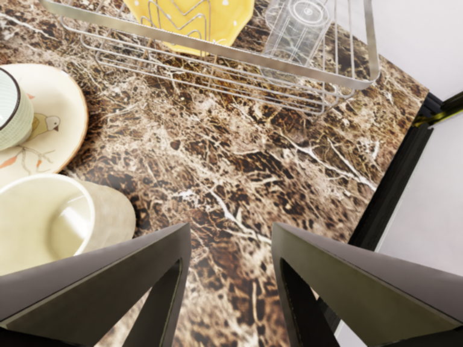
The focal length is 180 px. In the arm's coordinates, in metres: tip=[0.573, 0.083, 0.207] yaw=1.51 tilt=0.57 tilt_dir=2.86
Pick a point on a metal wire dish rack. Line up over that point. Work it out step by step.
Metal wire dish rack: pixel (216, 47)
Where the gripper would land: (213, 231)
Offset right in the image ≈ -0.007 m
Offset up in the image ≈ 0.196 m
Image right, in the arm's axes = (cos(yaw), sin(yaw)) = (cos(1.51), sin(1.51)) = (0.061, 0.998)
Image up, in the arm's axes = (-sin(yaw), cos(yaw)) = (-0.998, 0.061)
Move = offset right × image right + offset up × image up = -0.007 × (0.061, 0.998) + 0.196 × (-0.998, 0.061) = (-0.196, 0.005) m
New position = tip + move = (0.573, 0.083) + (-0.196, 0.005) = (0.377, 0.088) m
Distance to move = √((-0.196)² + 0.005²) = 0.196 m
Lined up before moving (within 0.02 m)? 0.196 ≥ 0.02, so no
